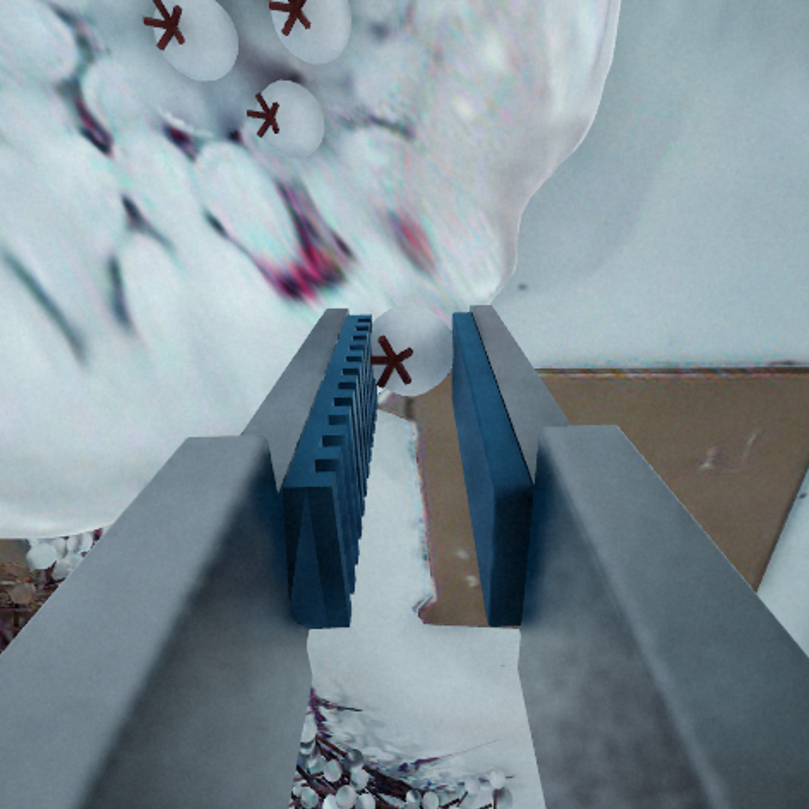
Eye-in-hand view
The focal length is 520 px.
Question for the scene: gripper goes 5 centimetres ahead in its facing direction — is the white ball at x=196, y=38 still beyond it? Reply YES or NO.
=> NO.
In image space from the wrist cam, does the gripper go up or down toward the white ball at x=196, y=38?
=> Up.
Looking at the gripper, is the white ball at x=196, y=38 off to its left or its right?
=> Left.
